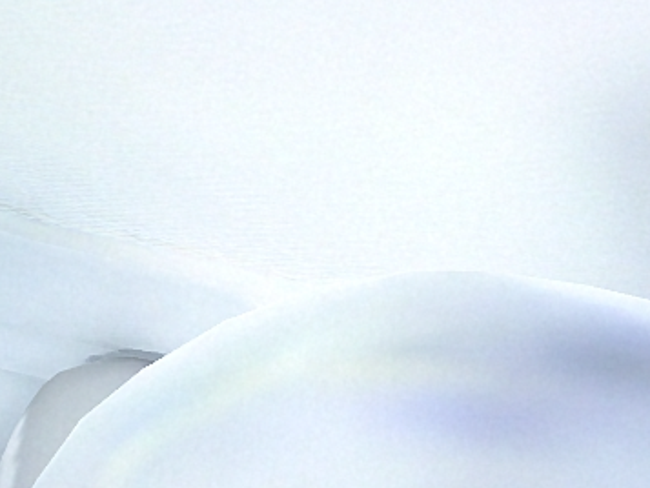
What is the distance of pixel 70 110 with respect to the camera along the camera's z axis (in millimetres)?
325

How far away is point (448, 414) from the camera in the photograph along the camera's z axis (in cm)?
9.7

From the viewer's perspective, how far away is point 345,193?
32.3 cm

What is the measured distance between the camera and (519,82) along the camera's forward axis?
10.55 inches

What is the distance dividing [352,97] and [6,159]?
0.10 meters

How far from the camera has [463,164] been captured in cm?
29.9

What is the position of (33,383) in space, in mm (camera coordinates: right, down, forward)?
(-81, 39, 460)

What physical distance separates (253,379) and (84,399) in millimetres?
325

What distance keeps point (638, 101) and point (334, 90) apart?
0.182 feet

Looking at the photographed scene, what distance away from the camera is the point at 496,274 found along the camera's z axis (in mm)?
110

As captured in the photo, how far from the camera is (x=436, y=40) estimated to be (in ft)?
0.87

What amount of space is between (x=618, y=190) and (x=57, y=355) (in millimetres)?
213

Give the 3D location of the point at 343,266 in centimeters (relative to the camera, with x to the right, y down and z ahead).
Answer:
(0.4, 0.5, 35.6)

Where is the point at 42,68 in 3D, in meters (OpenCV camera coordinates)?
(-0.053, -0.033, 0.313)

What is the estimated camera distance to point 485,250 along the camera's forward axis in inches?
12.92

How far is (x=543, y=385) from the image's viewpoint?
0.10m
